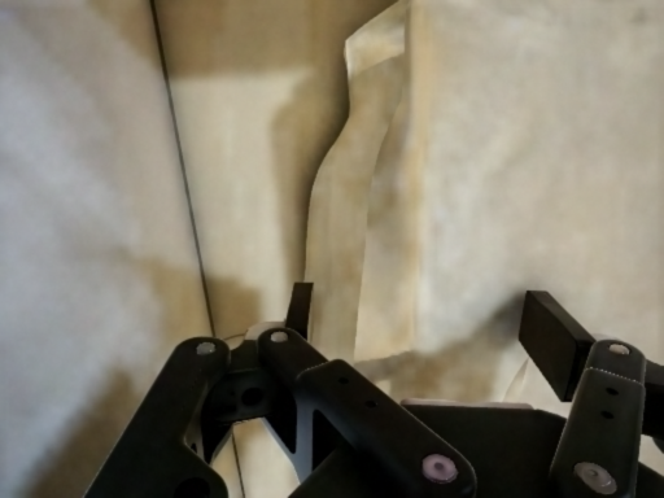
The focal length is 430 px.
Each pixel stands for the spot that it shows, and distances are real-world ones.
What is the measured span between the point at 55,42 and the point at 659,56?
0.19 metres

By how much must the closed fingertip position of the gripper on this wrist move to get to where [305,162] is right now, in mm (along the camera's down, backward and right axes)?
(-58, -17, -44)

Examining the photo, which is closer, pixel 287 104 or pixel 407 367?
pixel 407 367

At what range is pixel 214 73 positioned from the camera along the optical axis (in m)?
0.17

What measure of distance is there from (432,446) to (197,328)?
0.439 feet

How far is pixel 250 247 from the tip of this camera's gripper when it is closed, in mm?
76

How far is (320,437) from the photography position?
3.85 inches

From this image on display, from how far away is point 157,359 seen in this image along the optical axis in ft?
0.47

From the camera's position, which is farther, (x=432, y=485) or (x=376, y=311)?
(x=376, y=311)

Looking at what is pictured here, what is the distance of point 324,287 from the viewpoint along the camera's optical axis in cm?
20.2

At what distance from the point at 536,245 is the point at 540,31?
0.07 metres

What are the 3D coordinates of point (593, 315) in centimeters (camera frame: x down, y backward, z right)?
(2.7, -17.6, 10.7)

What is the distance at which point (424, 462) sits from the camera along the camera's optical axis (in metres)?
0.07

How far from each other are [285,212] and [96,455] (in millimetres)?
117

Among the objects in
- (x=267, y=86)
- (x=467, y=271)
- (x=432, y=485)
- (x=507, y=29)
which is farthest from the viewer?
(x=267, y=86)

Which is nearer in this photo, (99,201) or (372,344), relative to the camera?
(99,201)

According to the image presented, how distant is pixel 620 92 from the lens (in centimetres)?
14.9

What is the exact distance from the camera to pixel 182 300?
0.558ft

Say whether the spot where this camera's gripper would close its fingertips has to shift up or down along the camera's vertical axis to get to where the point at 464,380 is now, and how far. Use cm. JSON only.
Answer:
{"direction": "down", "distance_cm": 3.3}

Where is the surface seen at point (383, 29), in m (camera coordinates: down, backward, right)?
(-0.077, -0.150, 0.018)

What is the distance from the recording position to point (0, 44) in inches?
3.23

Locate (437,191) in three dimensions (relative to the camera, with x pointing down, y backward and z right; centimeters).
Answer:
(-1.7, -12.4, 3.0)

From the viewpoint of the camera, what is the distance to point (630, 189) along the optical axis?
16.2 cm

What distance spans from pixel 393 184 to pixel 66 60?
89mm

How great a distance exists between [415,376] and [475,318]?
0.101 ft

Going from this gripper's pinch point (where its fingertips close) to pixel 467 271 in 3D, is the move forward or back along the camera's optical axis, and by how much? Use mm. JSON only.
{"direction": "back", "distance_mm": 28}

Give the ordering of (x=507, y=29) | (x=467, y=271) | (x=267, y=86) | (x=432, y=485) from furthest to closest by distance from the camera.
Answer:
(x=267, y=86)
(x=467, y=271)
(x=507, y=29)
(x=432, y=485)
